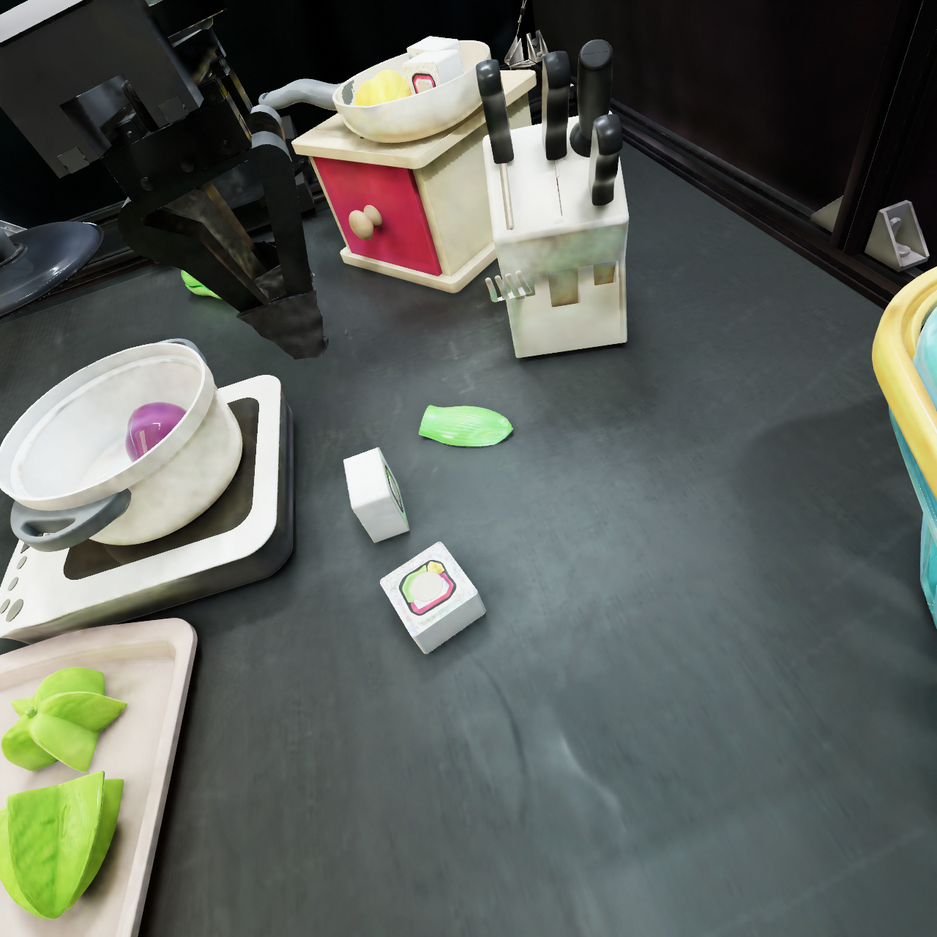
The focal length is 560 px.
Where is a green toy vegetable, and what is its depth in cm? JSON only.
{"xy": [476, 425], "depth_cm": 35.0}
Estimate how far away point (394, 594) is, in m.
0.269
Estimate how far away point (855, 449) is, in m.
0.289
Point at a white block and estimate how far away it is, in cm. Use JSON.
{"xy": [436, 586], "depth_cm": 26.6}
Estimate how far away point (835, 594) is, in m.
0.246
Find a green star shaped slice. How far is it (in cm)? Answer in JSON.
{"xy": [71, 735], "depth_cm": 26.3}
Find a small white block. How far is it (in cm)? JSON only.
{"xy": [376, 517], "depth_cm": 30.0}
